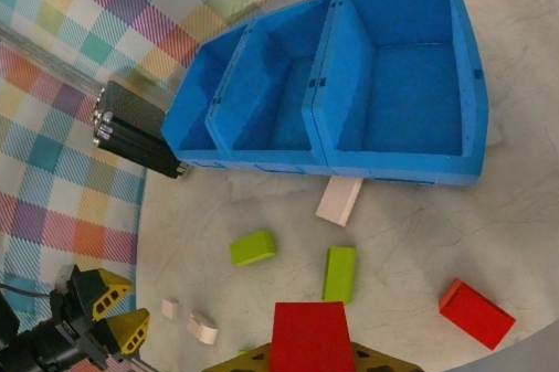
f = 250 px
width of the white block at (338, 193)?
36 mm
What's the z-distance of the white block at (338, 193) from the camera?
278 mm
